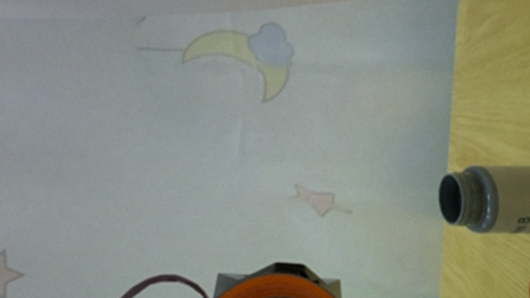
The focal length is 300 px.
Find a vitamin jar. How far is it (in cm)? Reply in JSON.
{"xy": [523, 204], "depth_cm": 20.4}
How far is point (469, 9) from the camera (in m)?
0.378
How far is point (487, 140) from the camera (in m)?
0.340
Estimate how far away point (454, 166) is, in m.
0.416
